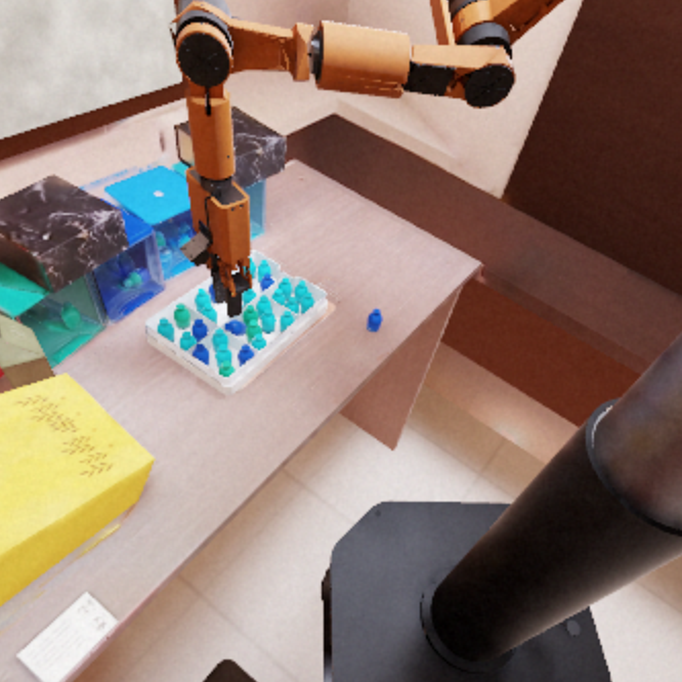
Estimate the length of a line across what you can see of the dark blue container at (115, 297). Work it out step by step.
True size ≈ 16.6 cm
Opposite edges: (103, 323), (153, 229)
Size in pixels = √((153 − 103)² + (323 − 229)²) = 106 px
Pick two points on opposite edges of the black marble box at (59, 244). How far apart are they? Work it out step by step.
True size ≈ 15.2 cm
Opposite edges: (29, 184), (77, 280)
Size in pixels = √((77 − 29)² + (280 − 184)²) = 107 px
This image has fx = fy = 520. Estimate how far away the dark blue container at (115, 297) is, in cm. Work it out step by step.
Depth = focal length × true size ÷ size in pixels = 520 × 16.6 ÷ 106 = 81.4 cm
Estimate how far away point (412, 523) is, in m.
1.061
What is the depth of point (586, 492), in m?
0.502
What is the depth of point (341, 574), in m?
0.975
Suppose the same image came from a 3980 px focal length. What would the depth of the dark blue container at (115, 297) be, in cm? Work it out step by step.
Depth = focal length × true size ÷ size in pixels = 3980 × 16.6 ÷ 106 = 623.3 cm
